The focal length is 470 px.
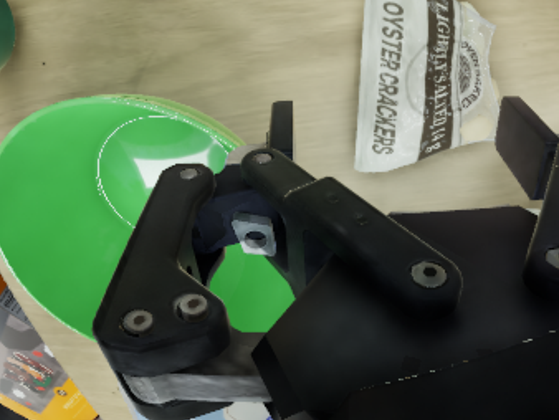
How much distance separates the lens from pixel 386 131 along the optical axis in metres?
0.22

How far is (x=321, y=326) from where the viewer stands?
0.254 feet

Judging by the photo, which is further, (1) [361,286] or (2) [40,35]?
(2) [40,35]

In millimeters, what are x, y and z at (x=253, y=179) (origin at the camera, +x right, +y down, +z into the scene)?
(-6, -7, 114)

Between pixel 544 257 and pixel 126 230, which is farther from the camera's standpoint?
pixel 126 230

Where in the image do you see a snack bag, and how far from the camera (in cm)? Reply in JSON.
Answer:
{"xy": [432, 113], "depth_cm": 20.8}

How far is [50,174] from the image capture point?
23.1 centimetres

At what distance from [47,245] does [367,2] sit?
8.29 inches

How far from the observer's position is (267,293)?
24.4cm

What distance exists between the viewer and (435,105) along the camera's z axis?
0.20 meters

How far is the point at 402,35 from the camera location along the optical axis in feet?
0.63

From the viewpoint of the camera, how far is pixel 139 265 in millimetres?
89

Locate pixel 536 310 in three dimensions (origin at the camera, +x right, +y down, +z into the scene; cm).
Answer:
(4.5, 1.9, 7.3)

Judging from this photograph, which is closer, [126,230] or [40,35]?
[40,35]

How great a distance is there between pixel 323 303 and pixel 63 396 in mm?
795

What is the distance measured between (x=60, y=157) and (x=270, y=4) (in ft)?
0.44

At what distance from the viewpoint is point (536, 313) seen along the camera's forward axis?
0.07 m

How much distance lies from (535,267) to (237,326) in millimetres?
197
